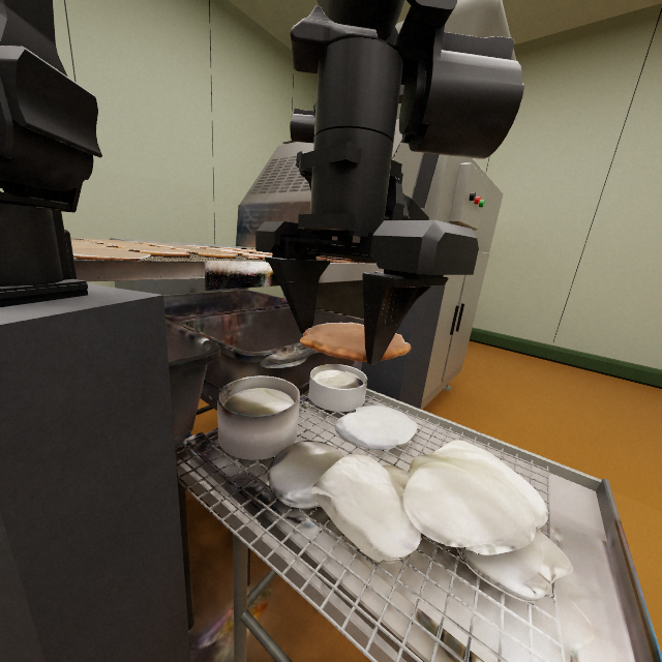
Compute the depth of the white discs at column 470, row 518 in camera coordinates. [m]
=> 0.336 m
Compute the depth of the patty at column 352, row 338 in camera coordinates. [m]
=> 0.255 m
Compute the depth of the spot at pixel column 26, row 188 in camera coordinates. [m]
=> 0.236 m
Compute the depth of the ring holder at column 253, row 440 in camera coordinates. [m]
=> 0.450 m
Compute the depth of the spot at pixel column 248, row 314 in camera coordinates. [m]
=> 1.024 m
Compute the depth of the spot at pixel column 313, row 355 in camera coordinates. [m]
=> 0.844 m
